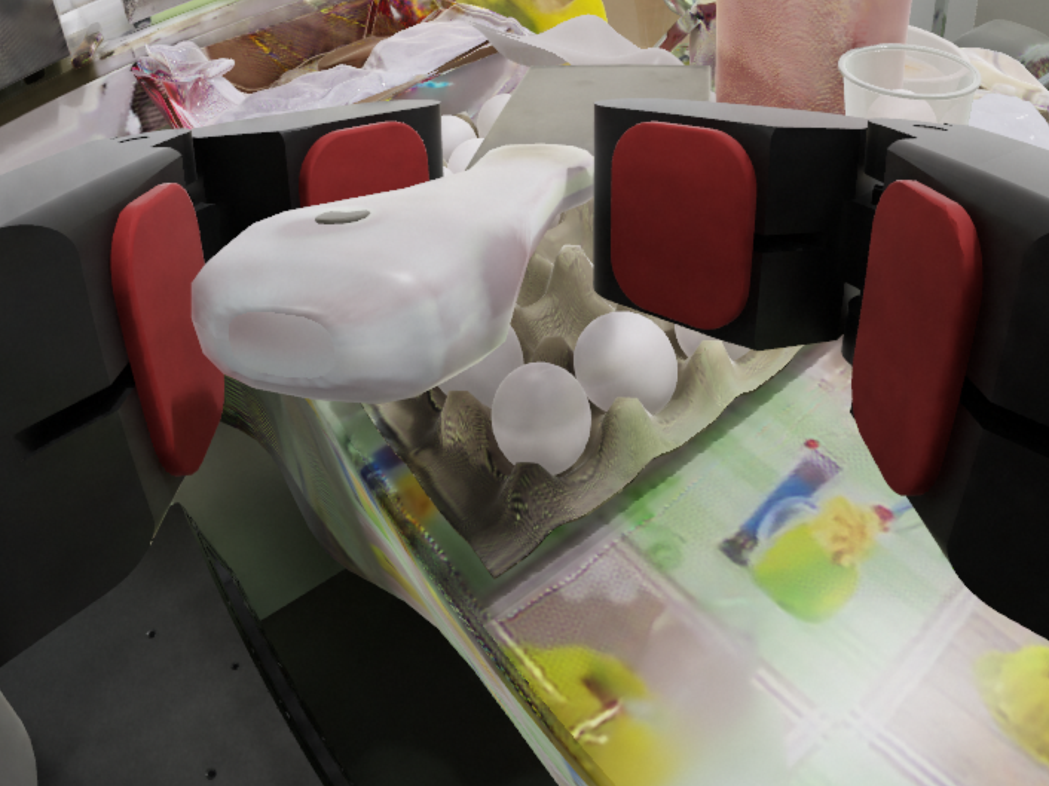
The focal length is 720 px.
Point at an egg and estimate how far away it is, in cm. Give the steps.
Position in the image: (531, 409)
Endpoints: (493, 404), (589, 429)
Span in the image = sqrt((589 - 493)^2 + (429 - 404)^2) = 99 px
Physical span: about 3.9 cm
Depth = focal length * physical span / span in the image = 720 * 3.9 / 99 = 28.4 cm
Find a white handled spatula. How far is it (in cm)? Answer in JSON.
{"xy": [357, 339], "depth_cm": 6.1}
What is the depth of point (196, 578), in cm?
69.8
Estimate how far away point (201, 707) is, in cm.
57.9
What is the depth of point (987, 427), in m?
0.061
